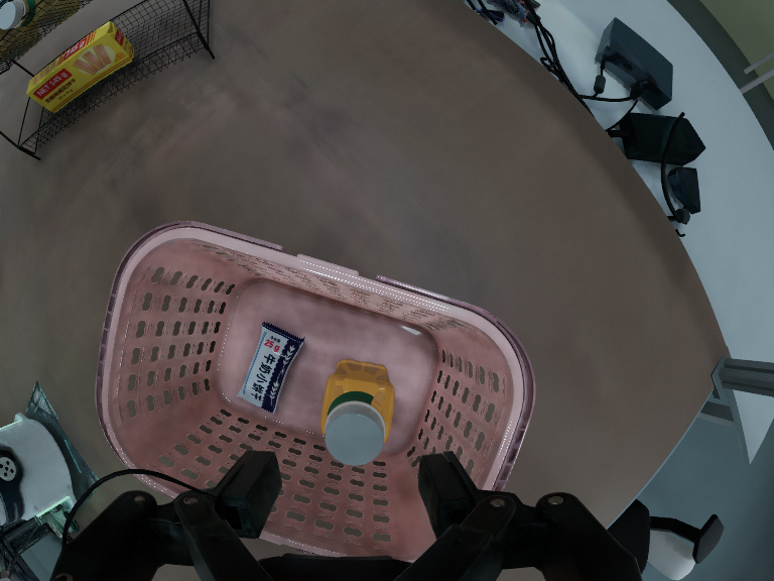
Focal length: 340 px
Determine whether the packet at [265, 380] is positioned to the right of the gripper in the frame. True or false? False
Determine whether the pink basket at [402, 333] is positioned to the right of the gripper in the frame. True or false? True
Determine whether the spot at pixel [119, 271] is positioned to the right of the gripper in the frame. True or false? False
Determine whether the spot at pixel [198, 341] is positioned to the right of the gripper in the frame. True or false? False
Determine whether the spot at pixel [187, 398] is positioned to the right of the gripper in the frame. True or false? False
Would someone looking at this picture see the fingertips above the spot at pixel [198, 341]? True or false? False.
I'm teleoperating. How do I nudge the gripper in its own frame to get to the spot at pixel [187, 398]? Go 17 centimetres to the left, 1 centimetre down and 14 centimetres forward.
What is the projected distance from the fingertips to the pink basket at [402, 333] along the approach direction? Estimated 20 centimetres.
